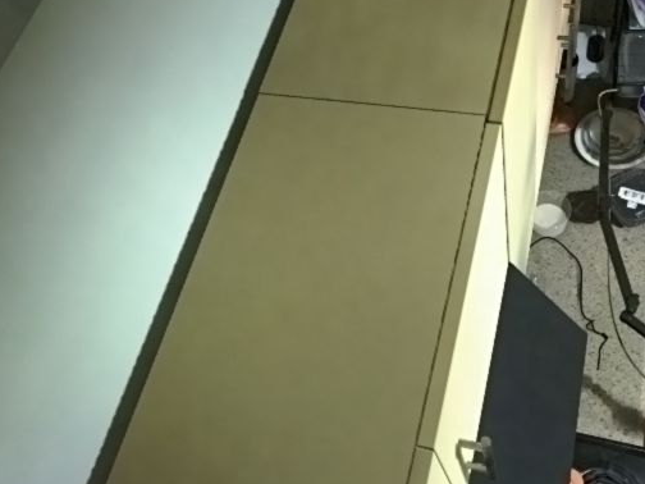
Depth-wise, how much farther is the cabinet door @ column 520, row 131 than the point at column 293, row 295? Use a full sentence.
Along the viewing axis, the cabinet door @ column 520, row 131 lies beyond the point at column 293, row 295 by 23.8 cm.
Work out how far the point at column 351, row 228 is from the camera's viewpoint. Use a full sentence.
The camera sees the point at column 351, row 228 at a depth of 80.9 cm.
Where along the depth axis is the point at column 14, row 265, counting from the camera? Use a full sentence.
The point at column 14, row 265 is at a depth of 61.0 cm.
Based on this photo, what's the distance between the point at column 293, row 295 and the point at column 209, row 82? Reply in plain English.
Straight-line distance, the point at column 293, row 295 to the point at column 209, row 82: 26.8 cm.
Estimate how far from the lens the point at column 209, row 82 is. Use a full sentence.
The range from the camera to the point at column 209, row 82 is 85.4 cm.
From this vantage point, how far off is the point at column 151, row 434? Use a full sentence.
From where the picture was taken, the point at column 151, row 434 is about 75.7 cm away.
